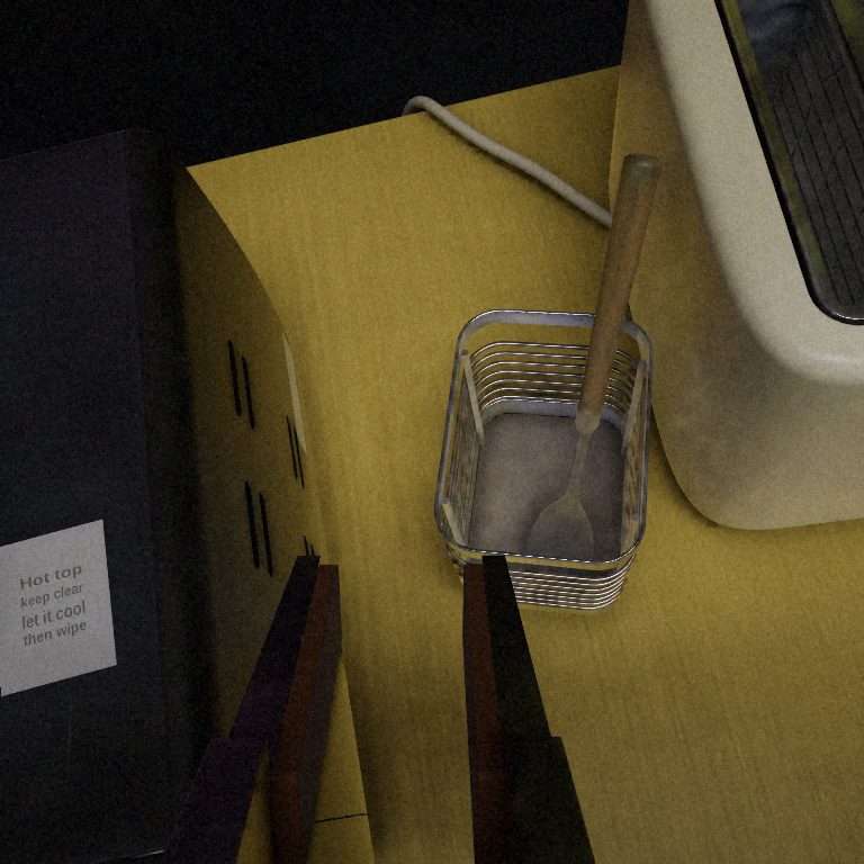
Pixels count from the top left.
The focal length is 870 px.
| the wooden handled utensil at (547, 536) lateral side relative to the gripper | Right |
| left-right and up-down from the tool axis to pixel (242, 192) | Left 10.7 cm, then up 1.7 cm |
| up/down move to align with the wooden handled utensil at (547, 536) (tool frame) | Down 10.6 cm |
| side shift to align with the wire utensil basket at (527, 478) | Right 5.0 cm |
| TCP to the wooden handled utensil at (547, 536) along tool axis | 21.2 cm |
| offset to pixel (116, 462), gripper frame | Left 7.9 cm, then down 1.5 cm, then forward 8.8 cm |
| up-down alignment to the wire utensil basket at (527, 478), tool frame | Down 9.6 cm |
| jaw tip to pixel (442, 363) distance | 31.5 cm |
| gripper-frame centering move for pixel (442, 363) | Right 1.1 cm, then down 5.8 cm |
